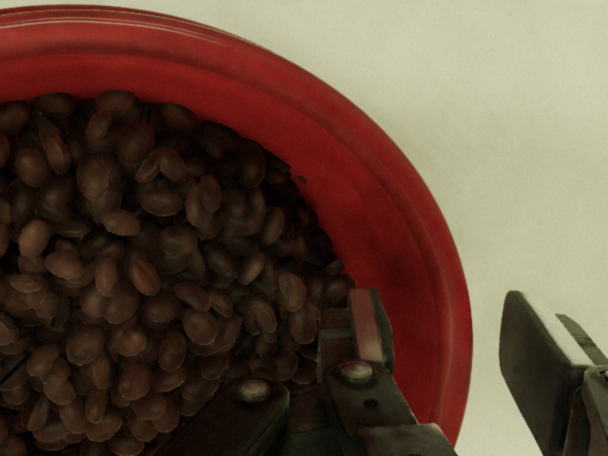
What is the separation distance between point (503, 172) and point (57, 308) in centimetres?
14.6

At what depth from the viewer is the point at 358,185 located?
0.514 feet

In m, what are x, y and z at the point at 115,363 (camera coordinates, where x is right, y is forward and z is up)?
(-0.048, 0.173, -0.034)

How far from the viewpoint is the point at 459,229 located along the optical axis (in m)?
0.231

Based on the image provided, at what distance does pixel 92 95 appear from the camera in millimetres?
156

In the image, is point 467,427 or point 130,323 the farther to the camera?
point 467,427

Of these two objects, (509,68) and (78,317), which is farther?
(509,68)

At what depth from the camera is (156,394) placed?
6.76 inches

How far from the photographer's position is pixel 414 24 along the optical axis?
204mm

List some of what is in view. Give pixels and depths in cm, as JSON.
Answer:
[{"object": "red bowl", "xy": [401, 232], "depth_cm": 15.4}, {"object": "coffee bean", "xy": [135, 142], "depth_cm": 15.5}]

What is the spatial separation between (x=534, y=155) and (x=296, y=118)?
0.118 meters

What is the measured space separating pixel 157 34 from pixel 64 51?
1.6cm

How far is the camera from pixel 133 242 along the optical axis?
6.42 inches

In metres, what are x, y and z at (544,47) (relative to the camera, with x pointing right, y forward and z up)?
(0.076, 0.218, 0.057)

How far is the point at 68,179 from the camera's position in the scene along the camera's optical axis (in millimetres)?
156

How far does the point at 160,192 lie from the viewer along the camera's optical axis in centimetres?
15.7

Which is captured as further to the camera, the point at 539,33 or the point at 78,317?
the point at 539,33

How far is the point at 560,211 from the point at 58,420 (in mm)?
173
